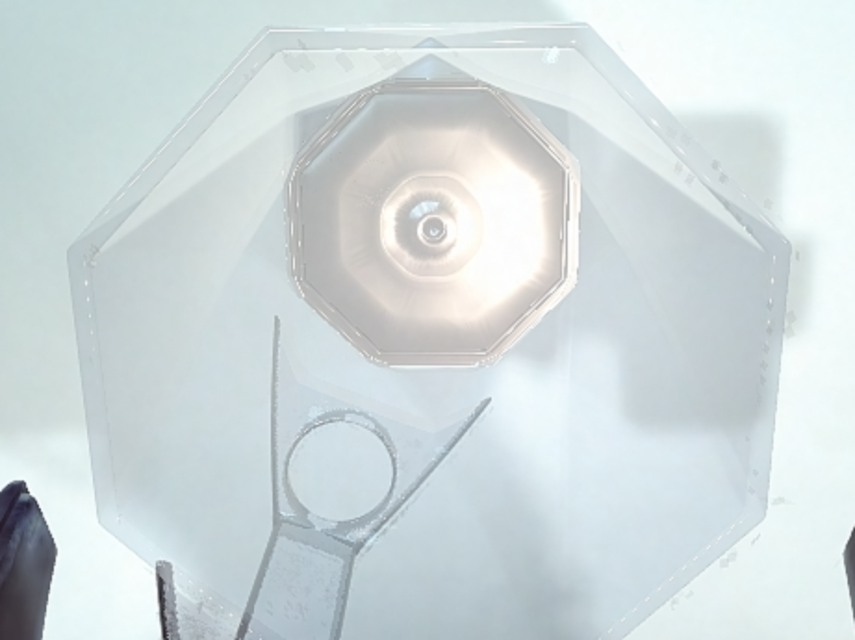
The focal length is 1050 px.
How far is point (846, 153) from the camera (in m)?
0.209
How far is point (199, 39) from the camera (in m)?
0.203
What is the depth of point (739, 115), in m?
0.207
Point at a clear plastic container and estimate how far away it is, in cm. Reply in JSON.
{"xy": [347, 258], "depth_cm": 21.0}
